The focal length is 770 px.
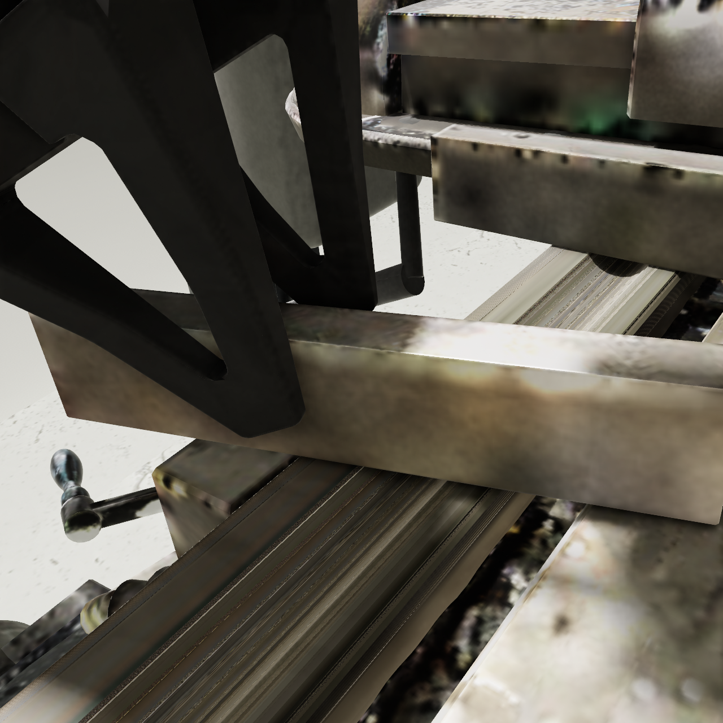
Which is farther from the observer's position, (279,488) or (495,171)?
(495,171)

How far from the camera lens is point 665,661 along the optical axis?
12.0 centimetres

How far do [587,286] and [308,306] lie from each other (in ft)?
0.35

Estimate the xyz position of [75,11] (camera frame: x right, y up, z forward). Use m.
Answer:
(-0.032, 0.039, 0.085)

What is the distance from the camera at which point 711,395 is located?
0.13 metres

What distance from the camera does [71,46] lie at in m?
0.09

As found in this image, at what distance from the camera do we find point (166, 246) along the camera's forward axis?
0.11 metres

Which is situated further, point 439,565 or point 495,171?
point 495,171

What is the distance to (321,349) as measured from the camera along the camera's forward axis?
15.1cm

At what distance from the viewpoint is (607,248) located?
236 millimetres

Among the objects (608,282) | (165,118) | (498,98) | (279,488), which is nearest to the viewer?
(165,118)

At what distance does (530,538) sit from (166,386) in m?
0.08

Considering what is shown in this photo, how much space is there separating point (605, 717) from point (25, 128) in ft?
0.39

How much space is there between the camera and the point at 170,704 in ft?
0.42

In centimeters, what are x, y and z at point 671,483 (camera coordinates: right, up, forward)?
(5.7, -2.2, 14.0)

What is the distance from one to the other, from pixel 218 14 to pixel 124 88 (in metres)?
0.07

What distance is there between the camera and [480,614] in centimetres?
15.0

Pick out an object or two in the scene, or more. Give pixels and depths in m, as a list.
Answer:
- crank handle (128, 507): 0.546 m
